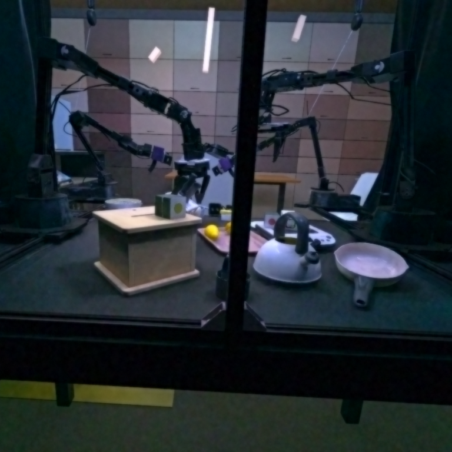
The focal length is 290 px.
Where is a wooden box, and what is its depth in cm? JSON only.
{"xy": [159, 251], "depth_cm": 49.1}
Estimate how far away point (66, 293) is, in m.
0.470
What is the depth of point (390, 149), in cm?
101.4
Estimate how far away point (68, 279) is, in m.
0.522
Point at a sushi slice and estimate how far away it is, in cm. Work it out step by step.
Location: (170, 207)
Edges: (174, 196), (174, 219)
Apparent size = 219 - 196 = 23 px
Physical size: about 4.0 cm
Distance from the camera = focal length * physical size / apparent size = 290 * 4.0 / 23 = 50.4 cm
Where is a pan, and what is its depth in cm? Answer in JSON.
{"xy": [371, 260], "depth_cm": 59.6}
